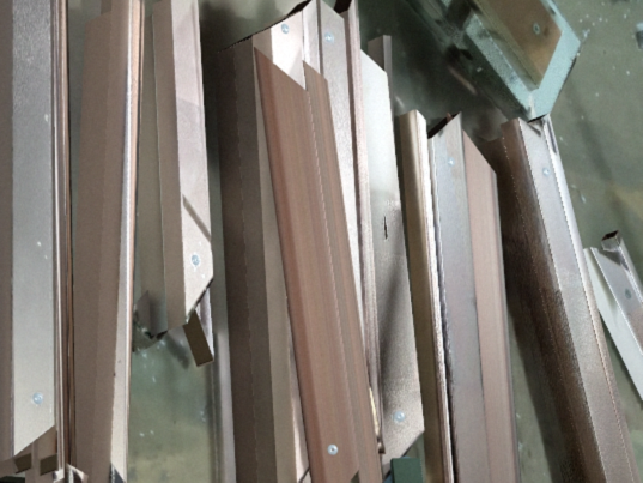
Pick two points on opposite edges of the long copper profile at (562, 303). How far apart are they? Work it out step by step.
Real size ≈ 6.2 cm
Opposite edges: (523, 314), (594, 296)
Apparent size = √((594 - 523)² + (314 - 296)²) = 73 px
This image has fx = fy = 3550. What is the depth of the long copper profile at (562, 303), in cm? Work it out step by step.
Depth = focal length · real size / apparent size = 3550 · 6.2 / 73 = 301.5 cm
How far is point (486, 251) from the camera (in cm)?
297.8
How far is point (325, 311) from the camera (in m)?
2.75
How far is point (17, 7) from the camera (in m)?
2.63
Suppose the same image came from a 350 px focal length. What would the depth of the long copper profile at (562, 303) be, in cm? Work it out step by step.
Depth = focal length · real size / apparent size = 350 · 6.2 / 73 = 29.7 cm
